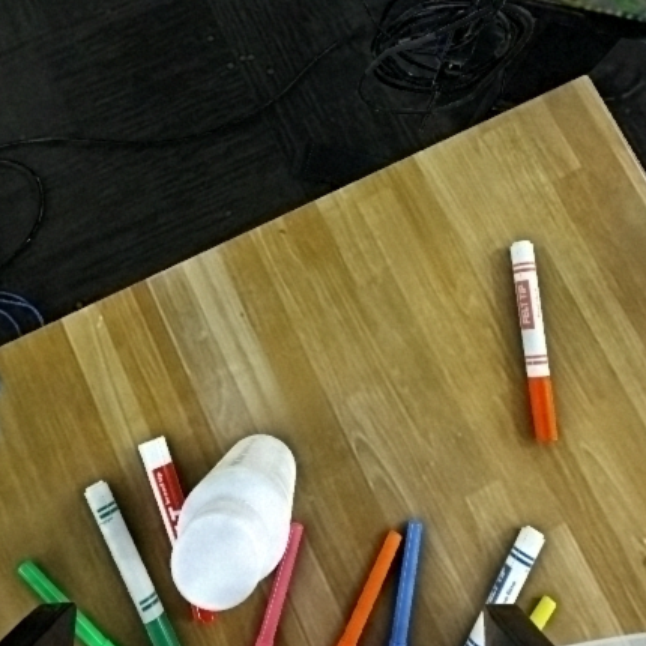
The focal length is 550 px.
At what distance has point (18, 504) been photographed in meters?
0.378

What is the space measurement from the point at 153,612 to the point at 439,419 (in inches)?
8.85

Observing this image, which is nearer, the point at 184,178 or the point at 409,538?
the point at 409,538

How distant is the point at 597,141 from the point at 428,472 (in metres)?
0.272

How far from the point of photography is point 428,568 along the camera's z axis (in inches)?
14.98

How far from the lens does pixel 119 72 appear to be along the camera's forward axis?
118.7 centimetres

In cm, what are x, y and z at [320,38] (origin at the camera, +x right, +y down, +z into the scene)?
(-0.5, -64.4, 120.3)

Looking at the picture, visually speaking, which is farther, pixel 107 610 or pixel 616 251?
pixel 616 251

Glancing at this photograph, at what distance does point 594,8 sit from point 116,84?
3.516 ft

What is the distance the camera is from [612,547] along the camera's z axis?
1.260 ft

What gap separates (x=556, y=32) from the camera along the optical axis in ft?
1.804

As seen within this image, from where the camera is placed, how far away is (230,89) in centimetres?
118.9

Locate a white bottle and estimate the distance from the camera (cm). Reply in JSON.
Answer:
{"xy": [256, 464], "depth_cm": 27.1}

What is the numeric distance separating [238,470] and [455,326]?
20.6cm

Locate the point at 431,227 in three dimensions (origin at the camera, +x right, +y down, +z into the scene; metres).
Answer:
(0.079, -0.070, 0.399)

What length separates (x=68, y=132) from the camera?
1174 mm

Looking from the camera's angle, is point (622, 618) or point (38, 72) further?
point (38, 72)

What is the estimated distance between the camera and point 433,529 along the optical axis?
1.255 ft
